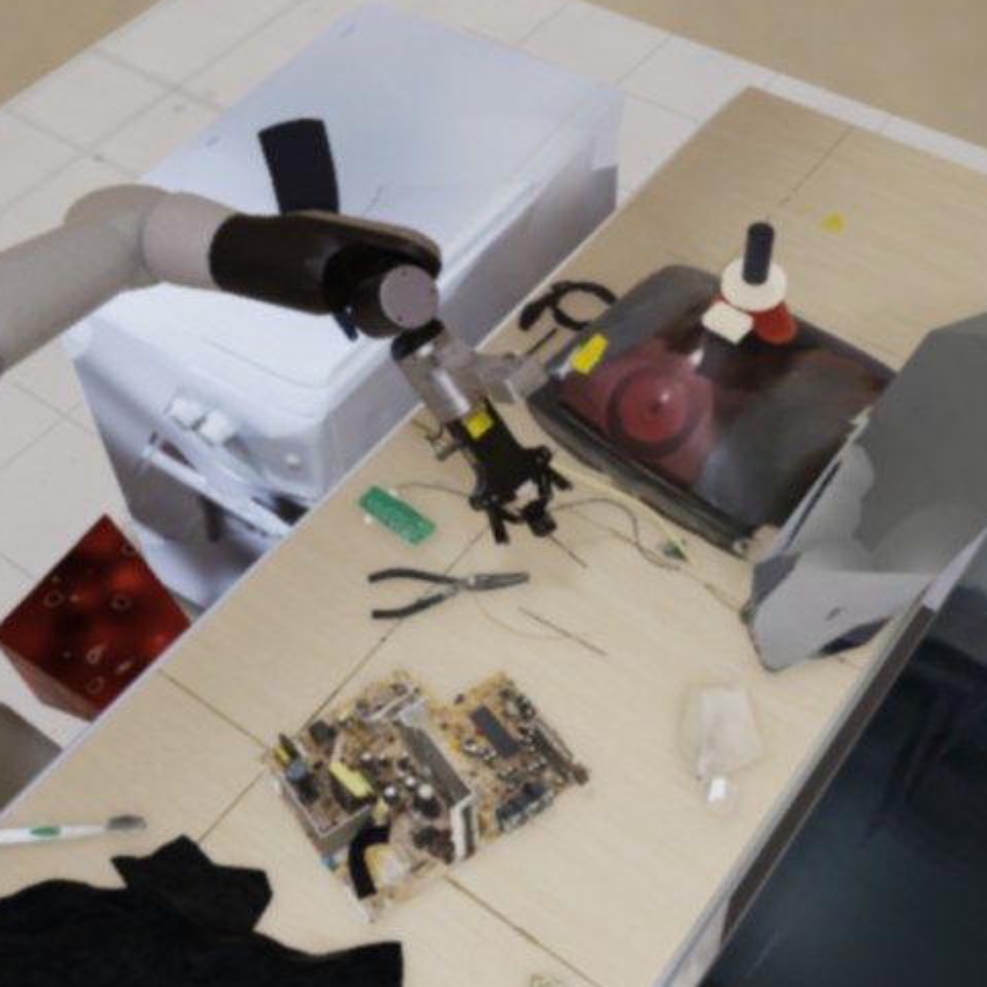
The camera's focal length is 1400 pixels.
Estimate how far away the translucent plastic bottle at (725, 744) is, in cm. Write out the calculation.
Real size ≈ 7.8 cm
Edge pixels: (681, 744), (761, 744)
Size in the image = 761 - 681 = 80 px
Depth = focal length × real size / size in the image = 1400 × 7.8 / 80 = 136.5 cm
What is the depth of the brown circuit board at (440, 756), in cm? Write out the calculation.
Real size ≈ 25.5 cm
Edge pixels: (309, 840), (531, 700)
Size in the image = √((531 - 309)² + (840 - 700)²) = 262 px
Depth = focal length × real size / size in the image = 1400 × 25.5 / 262 = 136.3 cm
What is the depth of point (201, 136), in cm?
215.6
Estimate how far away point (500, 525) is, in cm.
131.5
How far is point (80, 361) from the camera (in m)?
2.065
